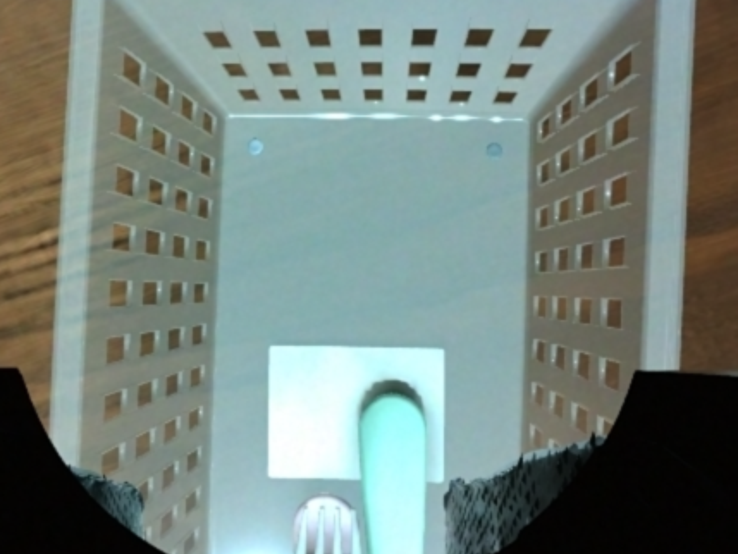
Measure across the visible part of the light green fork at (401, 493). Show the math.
Physical size ≈ 2.0 cm
Edges: (361, 493), (424, 493)
Size in the image = 424 - 361 = 63 px
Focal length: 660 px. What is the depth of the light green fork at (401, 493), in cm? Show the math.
Depth = focal length * physical size / size in the image = 660 * 2.0 / 63 = 21.0 cm
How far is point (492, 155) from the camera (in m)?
0.217
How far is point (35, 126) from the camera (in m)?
0.236
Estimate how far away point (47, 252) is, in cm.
23.5
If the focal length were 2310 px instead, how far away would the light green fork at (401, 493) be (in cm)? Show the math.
Depth = focal length * physical size / size in the image = 2310 * 2.0 / 63 = 73.3 cm
